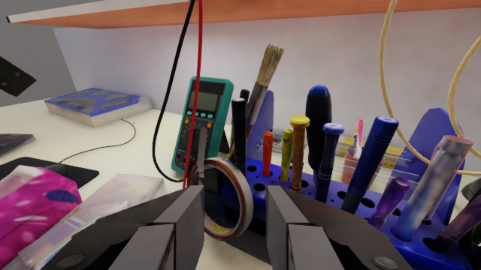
Is the orange-brown precision screwdriver seen at <298, 142> beyond where the jaws end up after a 4 cm advance along their pointing direction? Yes
Estimate how far from the lens the dark blue screwdriver seen at <332, 139> is. No need to be exact. 15 cm
Move the jaws to point at the dark blue screwdriver seen at <332, 139>: how far each way? No need to be exact. Right by 8 cm; up by 3 cm
How far is the spot at <376, 222> from my fingertips? No need to be exact. 13 cm
camera to the silver cylinder seen at <428, 187> distance pls
No need to be exact. 13 cm
how far should the hand go to the side and up or down to be in front of the silver cylinder seen at <428, 187>
No need to be exact. Right by 13 cm; up by 0 cm
my fingertips and the pink precision screwdriver seen at <455, 230>: how far apart? No need to be exact. 16 cm
In the end effector's frame, what displacement reaches the brown tape roll seen at <224, 166>? No need to be exact. Left by 1 cm; up by 1 cm; forward by 10 cm
